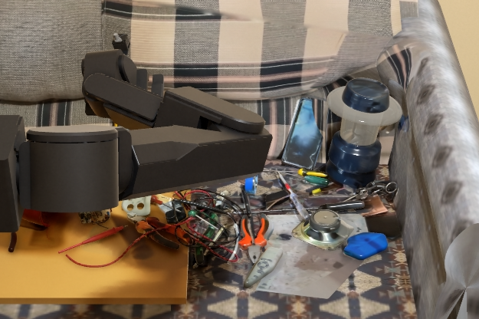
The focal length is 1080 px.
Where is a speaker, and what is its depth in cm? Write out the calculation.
Location: (319, 225)
Opposite edges: (308, 219), (339, 244)
Size in the image = √((339 - 308)² + (244 - 219)²) = 40 px
Real size ≈ 7.9 cm
Distance = focal length · real size / size in the image = 1080 · 7.9 / 40 = 213.3 cm
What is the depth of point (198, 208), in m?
2.229
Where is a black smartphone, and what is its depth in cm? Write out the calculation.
Location: (304, 146)
Opposite edges: (290, 128), (322, 138)
Size in the image = √((322 - 290)² + (138 - 128)²) = 34 px
Real size ≈ 7.4 cm
Distance = focal length · real size / size in the image = 1080 · 7.4 / 34 = 235.1 cm
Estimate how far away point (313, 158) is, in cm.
236.9
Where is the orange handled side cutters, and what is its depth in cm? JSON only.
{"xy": [141, 222], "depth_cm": 215.6}
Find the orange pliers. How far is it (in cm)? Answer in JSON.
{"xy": [251, 251], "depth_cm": 211.6}
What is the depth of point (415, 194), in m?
2.117
